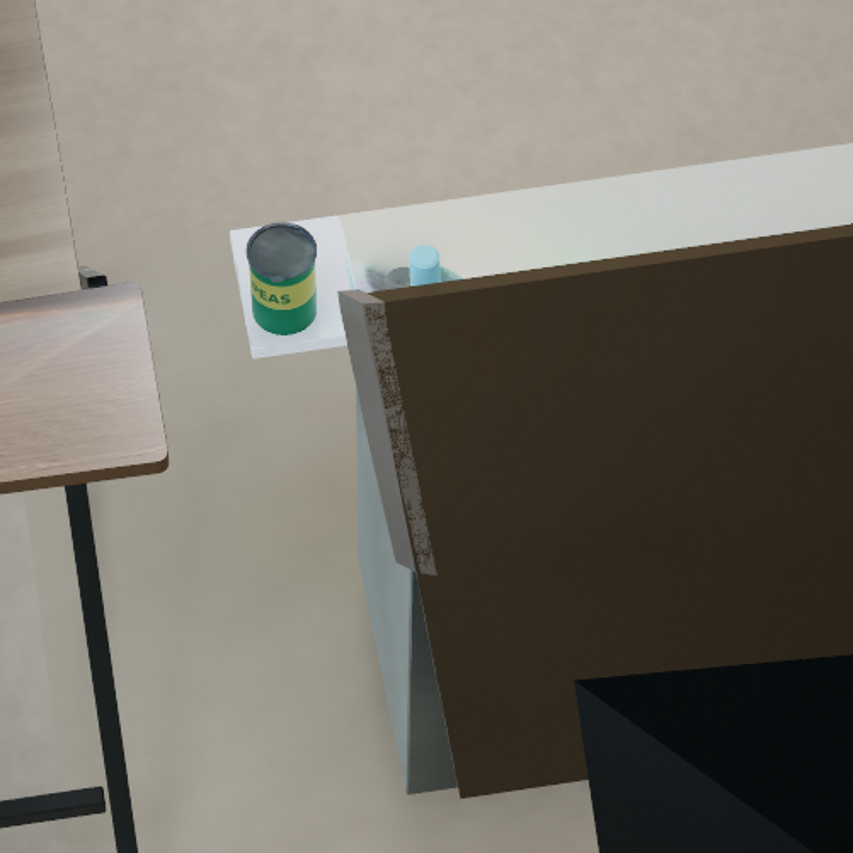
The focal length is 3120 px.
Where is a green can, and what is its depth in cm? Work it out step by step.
Location: (290, 252)
Edges: (280, 223), (280, 334)
Size in pixels = 334 - 223 = 111 px
Physical size: about 9.9 cm
Distance = focal length * physical size / size in pixels = 3120 * 9.9 / 111 = 278.3 cm
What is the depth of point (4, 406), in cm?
231.5
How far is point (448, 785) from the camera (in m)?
3.021
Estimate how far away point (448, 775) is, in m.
3.004
